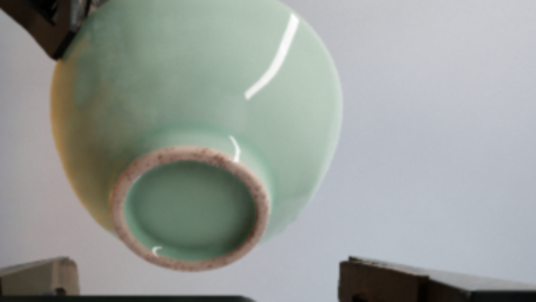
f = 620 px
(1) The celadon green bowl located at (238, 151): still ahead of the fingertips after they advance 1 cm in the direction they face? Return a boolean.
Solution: true
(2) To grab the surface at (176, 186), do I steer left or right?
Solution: Looks like left.
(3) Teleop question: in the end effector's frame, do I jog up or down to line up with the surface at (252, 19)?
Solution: The gripper should go up.
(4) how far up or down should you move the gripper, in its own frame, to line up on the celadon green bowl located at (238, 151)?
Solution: You'd move 32 mm up.
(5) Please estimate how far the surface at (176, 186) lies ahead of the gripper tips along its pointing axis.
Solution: Roughly 29 mm ahead of the tips.
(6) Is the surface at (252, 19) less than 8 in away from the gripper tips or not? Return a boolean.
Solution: true
